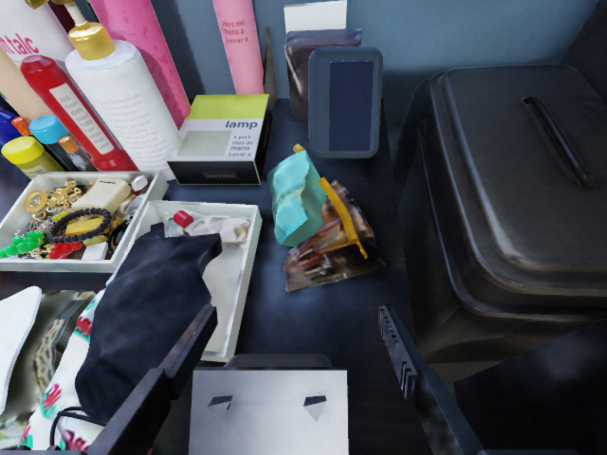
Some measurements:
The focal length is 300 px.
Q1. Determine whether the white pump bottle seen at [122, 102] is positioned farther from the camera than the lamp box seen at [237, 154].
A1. nope

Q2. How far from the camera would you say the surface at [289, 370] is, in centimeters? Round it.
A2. The surface at [289, 370] sits about 5 cm away.

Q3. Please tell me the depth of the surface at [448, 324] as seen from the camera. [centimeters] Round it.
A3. 41 cm, roughly.

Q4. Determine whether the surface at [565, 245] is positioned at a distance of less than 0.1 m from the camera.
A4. nope

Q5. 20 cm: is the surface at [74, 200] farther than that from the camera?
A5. yep

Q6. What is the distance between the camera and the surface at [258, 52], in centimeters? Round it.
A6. I'd estimate 45 cm.

